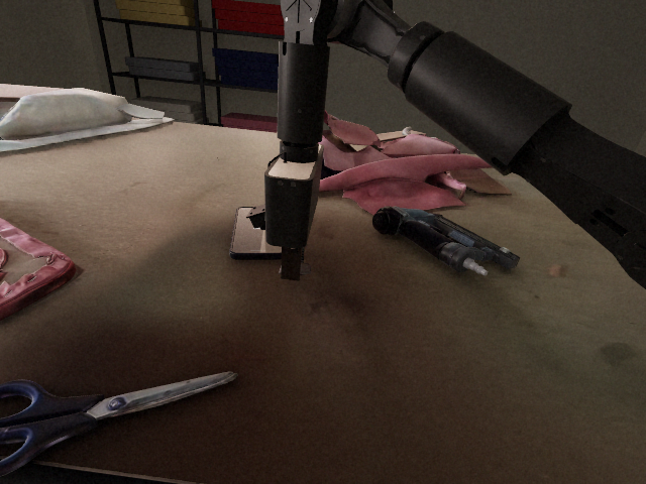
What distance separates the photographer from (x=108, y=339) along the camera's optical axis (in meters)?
0.345

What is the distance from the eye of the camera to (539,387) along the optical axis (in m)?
0.341

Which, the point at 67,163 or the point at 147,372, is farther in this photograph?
the point at 67,163

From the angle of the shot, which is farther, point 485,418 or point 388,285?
point 388,285

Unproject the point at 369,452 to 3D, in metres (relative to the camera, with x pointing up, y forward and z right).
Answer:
(-0.168, 0.270, 0.038)

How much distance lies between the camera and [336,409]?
0.299 metres

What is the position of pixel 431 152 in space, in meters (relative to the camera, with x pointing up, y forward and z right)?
(0.260, 0.981, 0.316)

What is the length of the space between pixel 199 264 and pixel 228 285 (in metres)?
0.068

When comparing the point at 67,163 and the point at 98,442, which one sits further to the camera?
the point at 67,163

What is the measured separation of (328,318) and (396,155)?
0.693m

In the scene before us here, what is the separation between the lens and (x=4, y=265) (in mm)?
400

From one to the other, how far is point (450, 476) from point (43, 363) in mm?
368

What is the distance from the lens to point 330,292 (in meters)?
0.446

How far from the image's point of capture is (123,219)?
0.572m

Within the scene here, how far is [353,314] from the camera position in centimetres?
41.3

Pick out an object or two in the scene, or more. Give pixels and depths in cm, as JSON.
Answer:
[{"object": "scissors", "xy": [40, 427], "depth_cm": 25.4}, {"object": "pale folded material", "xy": [55, 122], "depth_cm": 93.0}]

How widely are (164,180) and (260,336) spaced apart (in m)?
0.526

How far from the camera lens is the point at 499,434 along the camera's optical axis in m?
0.293
